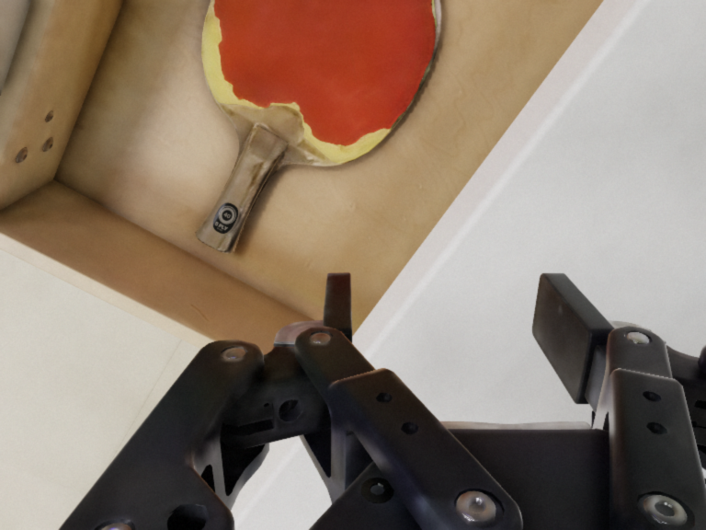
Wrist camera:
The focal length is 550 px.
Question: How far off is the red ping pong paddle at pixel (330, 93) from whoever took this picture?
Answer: 0.383 m

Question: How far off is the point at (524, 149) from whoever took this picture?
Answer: 0.246 m

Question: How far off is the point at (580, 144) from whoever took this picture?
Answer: 0.243 m

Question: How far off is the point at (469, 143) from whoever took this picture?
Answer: 0.408 m

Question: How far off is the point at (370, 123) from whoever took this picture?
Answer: 0.392 m

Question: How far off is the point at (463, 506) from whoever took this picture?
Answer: 0.072 m

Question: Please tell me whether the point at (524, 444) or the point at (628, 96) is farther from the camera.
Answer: the point at (628, 96)

